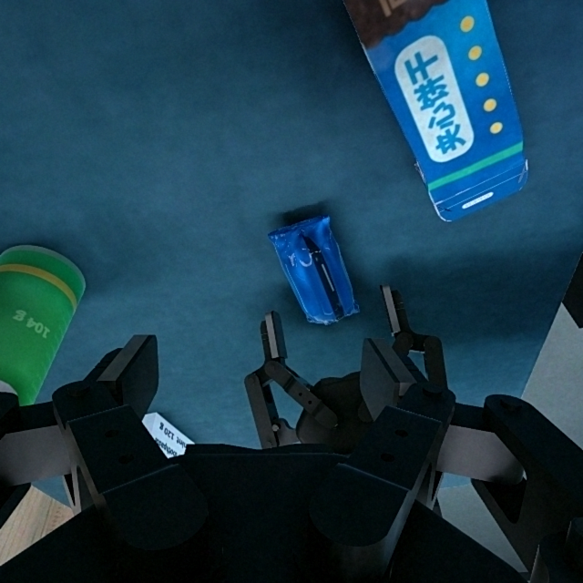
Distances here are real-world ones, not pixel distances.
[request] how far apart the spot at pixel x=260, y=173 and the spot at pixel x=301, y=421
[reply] 7.0 inches
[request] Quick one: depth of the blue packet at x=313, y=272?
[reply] 11.4 inches
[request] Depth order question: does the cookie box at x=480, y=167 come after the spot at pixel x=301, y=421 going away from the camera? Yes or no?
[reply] no
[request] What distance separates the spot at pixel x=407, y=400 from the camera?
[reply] 4.2 inches
